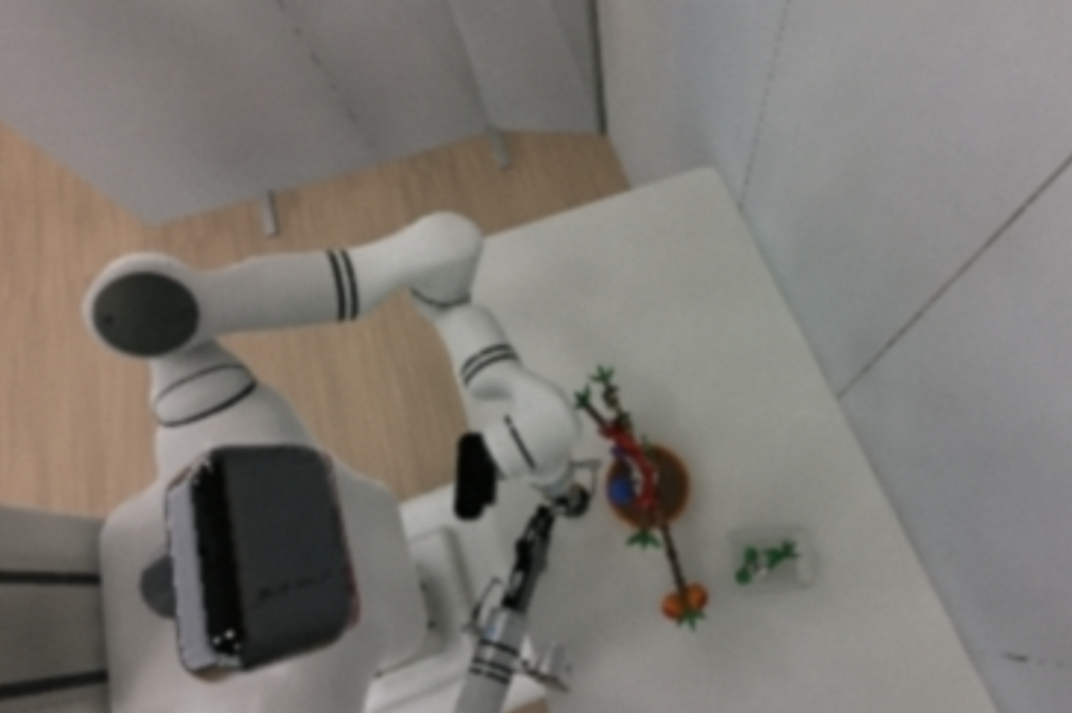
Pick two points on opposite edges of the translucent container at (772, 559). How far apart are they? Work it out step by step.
Actual span ≈ 12.4 cm
Edge pixels: (728, 559), (812, 559)
Span in pixels = 812 - 728 = 84 px
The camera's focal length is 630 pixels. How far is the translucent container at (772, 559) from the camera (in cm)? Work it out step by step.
Distance from the camera = focal length * actual span / span in pixels = 630 * 12.4 / 84 = 93.0 cm
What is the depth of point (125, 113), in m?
1.71
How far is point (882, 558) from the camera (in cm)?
95.5
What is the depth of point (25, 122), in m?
1.65
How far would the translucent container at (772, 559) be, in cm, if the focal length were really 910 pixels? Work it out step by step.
Distance from the camera = focal length * actual span / span in pixels = 910 * 12.4 / 84 = 134.3 cm
